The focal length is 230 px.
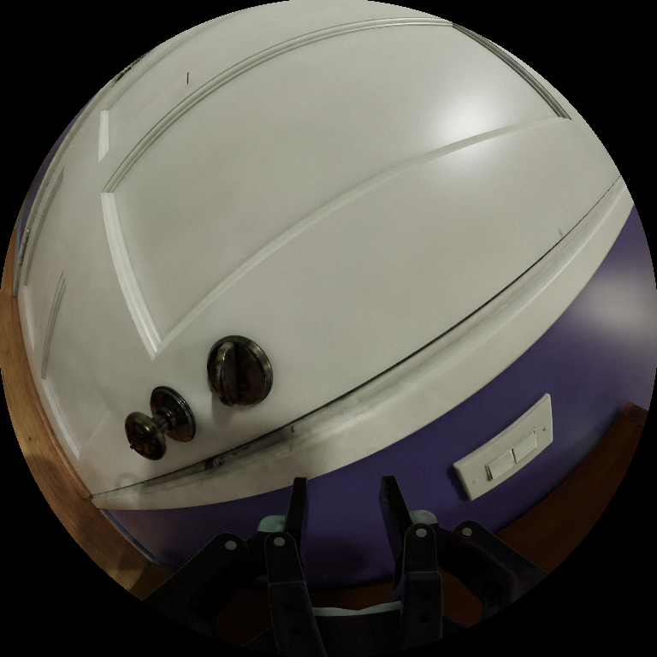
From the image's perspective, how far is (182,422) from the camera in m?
0.183

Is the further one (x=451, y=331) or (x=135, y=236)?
(x=135, y=236)

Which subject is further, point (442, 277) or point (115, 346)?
point (115, 346)

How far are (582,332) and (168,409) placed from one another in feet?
1.496

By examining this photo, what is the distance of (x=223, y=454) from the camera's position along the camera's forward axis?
0.638 ft

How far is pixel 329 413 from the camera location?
0.175 meters

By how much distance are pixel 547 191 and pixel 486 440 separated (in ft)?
0.866

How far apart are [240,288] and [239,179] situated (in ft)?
0.360

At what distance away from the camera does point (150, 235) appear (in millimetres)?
187

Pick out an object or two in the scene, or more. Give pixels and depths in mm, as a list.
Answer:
- light switch (486,454): 160 mm

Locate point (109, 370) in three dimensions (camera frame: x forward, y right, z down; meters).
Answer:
(0.204, -0.296, 0.057)

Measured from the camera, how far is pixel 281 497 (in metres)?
0.198

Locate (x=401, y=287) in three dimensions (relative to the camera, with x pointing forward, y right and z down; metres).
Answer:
(0.157, 0.053, -0.030)

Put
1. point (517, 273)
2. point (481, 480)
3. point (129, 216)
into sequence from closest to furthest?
point (517, 273)
point (481, 480)
point (129, 216)

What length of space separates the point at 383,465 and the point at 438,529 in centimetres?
12.8

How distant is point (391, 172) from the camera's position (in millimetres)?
154

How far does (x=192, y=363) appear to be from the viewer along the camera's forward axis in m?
0.184

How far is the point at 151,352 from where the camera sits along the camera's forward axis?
192 millimetres
